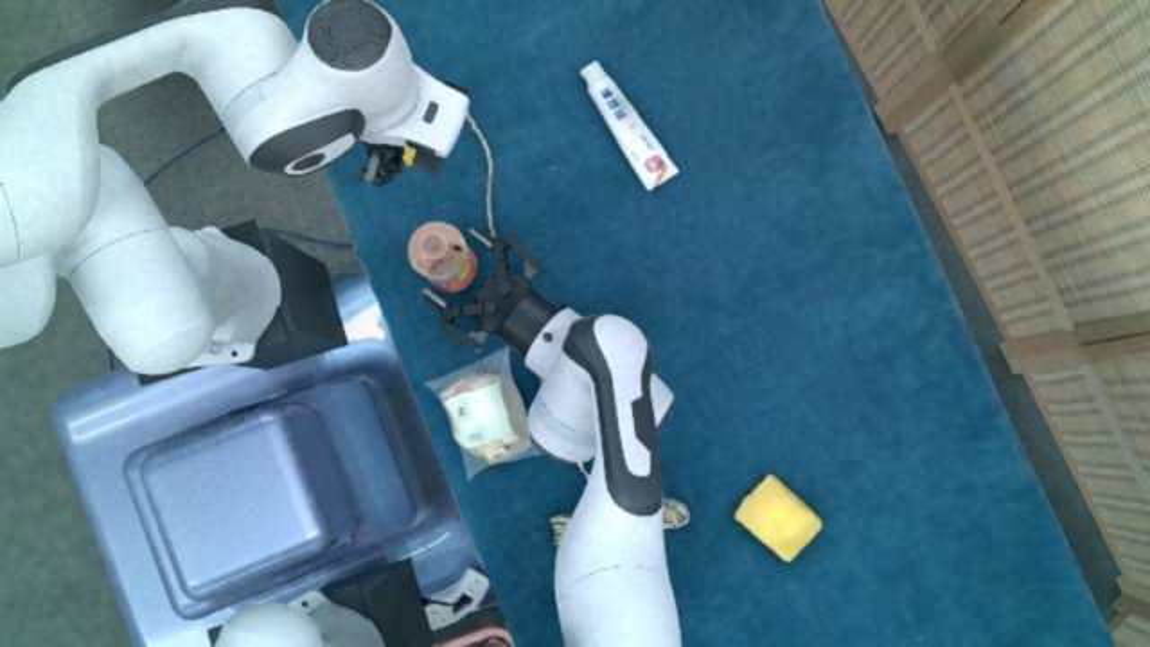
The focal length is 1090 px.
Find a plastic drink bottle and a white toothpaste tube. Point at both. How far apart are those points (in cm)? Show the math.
Plastic drink bottle: at (437, 254), depth ≈ 125.0 cm
White toothpaste tube: at (620, 117), depth ≈ 144.3 cm
Gap across the image ≈ 29.2 cm
Depth gap = 144.3 − 125.0 = 19.3 cm
Distance = √(gap across the image² + depth gap²) = √(29.2² + 19.3²) = 35.0 cm
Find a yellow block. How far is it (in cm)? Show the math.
Pixel: (764, 514)
Edge pixels: (751, 493), (805, 544)
Span in the image = √((805 − 751)² + (544 − 493)²) = 74 px
Physical span ≈ 9.5 cm
Distance = focal length × physical span ÷ span in the image = 1090 × 9.5 ÷ 74 = 139.9 cm
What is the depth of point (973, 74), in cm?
175.5
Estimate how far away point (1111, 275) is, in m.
1.615
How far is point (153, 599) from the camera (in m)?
1.770
